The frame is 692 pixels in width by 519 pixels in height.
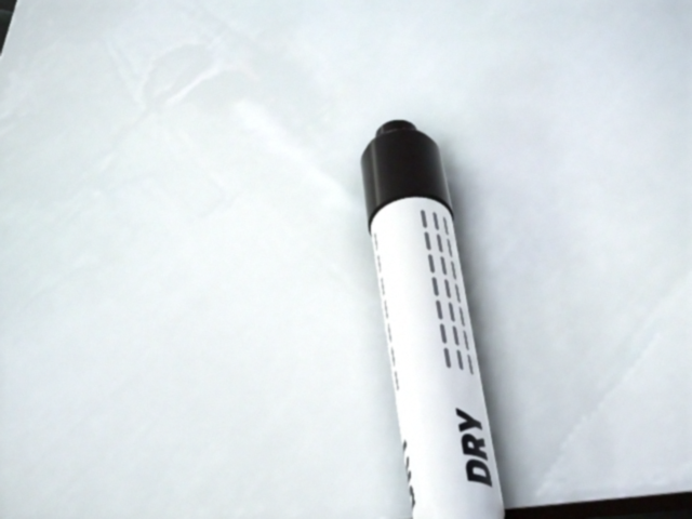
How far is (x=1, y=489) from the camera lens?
0.52 meters

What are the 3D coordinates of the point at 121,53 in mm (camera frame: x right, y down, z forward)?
(-58, -53, 594)

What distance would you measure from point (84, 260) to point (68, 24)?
0.287 feet

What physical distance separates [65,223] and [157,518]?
101 mm

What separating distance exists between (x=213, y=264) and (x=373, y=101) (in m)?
0.05

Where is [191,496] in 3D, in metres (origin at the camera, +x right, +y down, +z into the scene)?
(-0.033, 0.051, 0.491)

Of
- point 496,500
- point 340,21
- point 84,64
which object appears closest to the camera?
point 496,500

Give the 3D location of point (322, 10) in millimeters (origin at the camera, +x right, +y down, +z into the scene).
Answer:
(-6, -62, 567)

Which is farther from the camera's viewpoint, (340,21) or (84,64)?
(84,64)

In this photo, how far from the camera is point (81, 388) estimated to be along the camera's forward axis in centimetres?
52.7

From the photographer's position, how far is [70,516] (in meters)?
0.50

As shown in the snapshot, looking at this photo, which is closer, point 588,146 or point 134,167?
point 588,146

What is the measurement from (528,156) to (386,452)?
3.02 inches

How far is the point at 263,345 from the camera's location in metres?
0.51

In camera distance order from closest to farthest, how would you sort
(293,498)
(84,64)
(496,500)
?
(496,500), (293,498), (84,64)

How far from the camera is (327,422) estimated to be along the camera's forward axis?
0.48m

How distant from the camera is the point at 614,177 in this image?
1.602 ft

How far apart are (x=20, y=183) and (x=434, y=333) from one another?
0.526 feet

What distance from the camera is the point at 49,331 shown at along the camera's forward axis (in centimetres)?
54.4

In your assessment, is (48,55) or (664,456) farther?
(48,55)

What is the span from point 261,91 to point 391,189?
8.0cm

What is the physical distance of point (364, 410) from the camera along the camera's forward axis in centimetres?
48.2

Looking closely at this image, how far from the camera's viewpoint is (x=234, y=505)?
1.587ft
